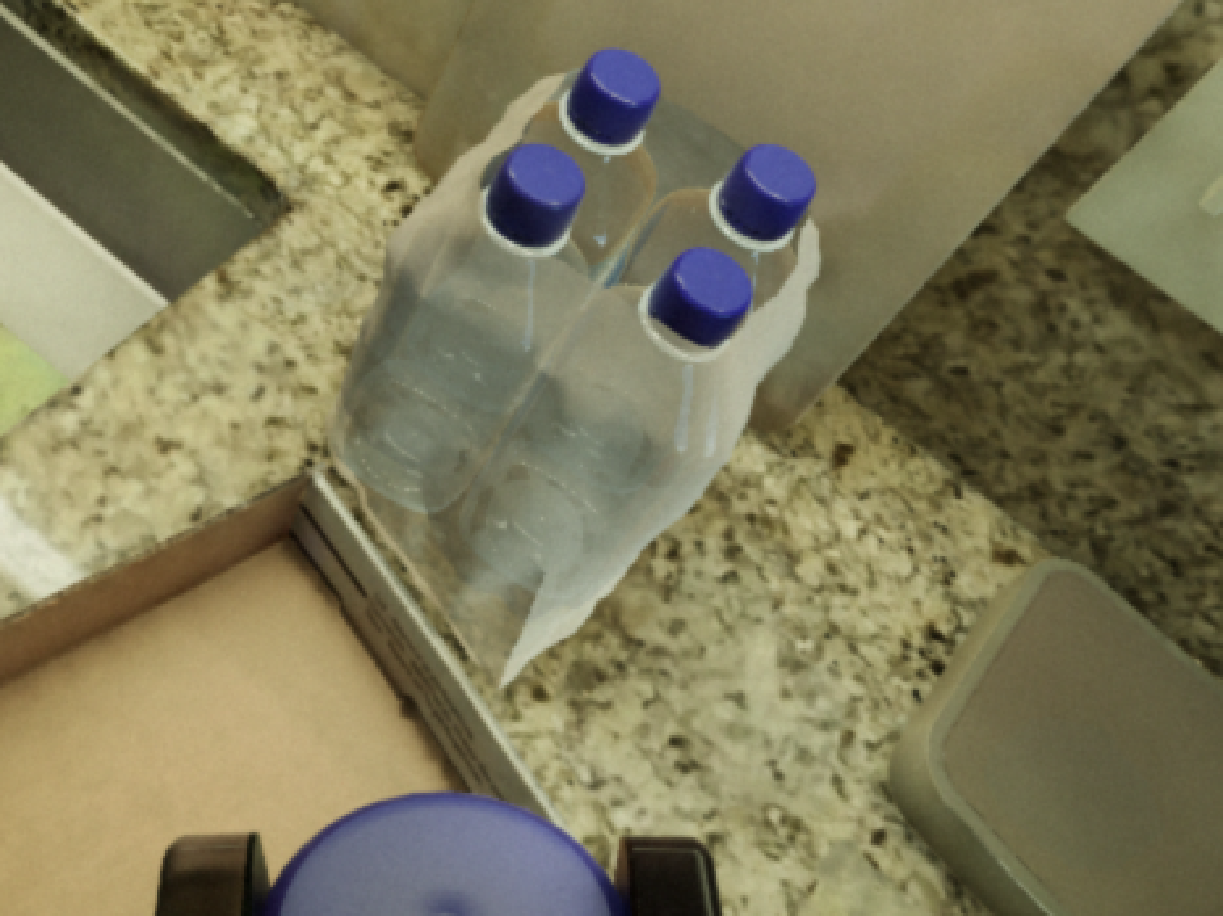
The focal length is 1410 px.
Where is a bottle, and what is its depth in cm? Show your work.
Position in the image: (725, 292)
Opposite edges: (664, 325), (710, 249)
Size in the image = √((710 - 664)² + (325 - 249)²) = 89 px
Physical size ≈ 3.0 cm
Depth = focal length · physical size / size in the image = 1410 · 3.0 / 89 = 47.5 cm
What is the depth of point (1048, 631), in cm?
60.0
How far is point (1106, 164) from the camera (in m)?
0.540
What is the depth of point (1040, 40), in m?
0.493
